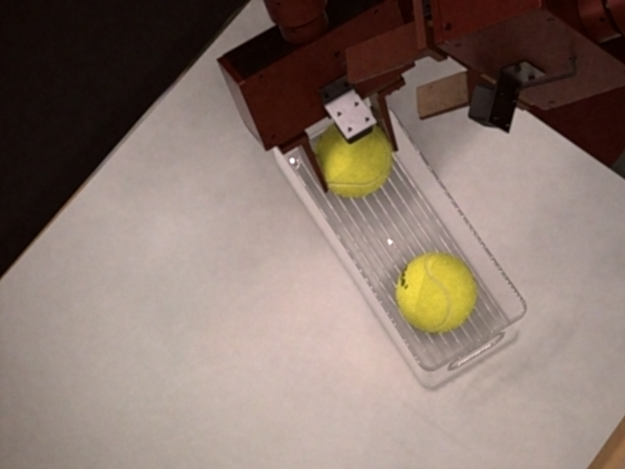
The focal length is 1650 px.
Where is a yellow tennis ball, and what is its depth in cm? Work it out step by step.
Location: (428, 288)
Endpoints: (395, 292), (477, 292)
Size in the image = 477 - 395 = 82 px
Physical size ≈ 6.7 cm
Distance from the camera = focal length · physical size / size in the image = 1650 · 6.7 / 82 = 134.8 cm
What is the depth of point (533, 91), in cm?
107.7
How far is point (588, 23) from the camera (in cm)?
100.7
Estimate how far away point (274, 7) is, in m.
1.24
